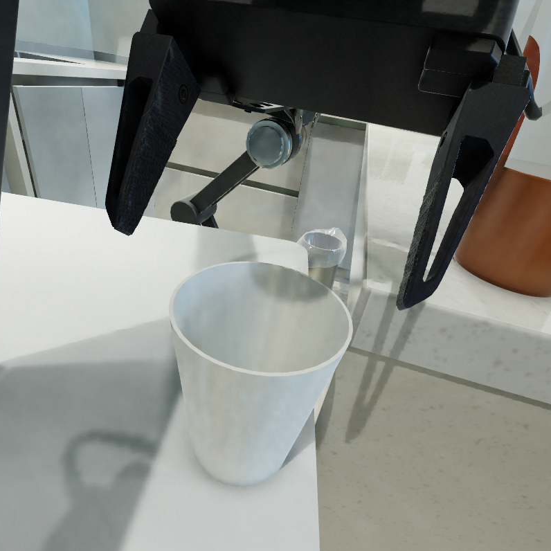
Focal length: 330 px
How far does the camera sit from the white cup at (x=253, y=352) (m)? Digits only.
0.193
Pixel (x=363, y=307) or pixel (x=388, y=96), farther from camera?
pixel (x=363, y=307)
In this picture, how far from the camera is pixel (x=282, y=358) (m)? Digits only.
0.189
In three-dimensional space, how far apart are the white cup at (x=253, y=352) and pixel (x=116, y=143) (m)? Digits only.
0.126
How do pixel (x=116, y=143) and pixel (x=141, y=470) compare, which is closer to the camera?
pixel (x=116, y=143)
Could you check which is nearer to the camera, pixel (x=372, y=398) or pixel (x=129, y=106)?
pixel (x=129, y=106)
